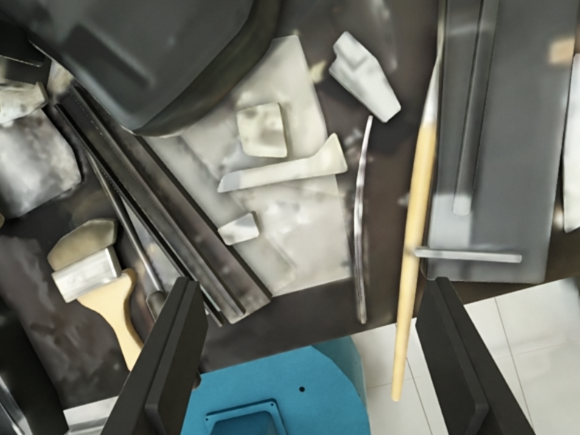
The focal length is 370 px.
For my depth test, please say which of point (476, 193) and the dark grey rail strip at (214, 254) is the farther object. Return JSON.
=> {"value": "dark grey rail strip at (214, 254)"}
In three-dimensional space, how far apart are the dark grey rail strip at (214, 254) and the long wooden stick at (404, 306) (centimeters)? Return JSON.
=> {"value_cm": 17.0}
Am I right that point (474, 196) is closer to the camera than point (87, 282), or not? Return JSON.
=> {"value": true}
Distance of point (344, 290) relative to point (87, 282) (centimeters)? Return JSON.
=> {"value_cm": 23.3}
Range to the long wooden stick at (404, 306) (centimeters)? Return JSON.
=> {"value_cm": 31.6}
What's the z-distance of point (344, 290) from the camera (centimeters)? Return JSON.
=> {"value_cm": 33.3}
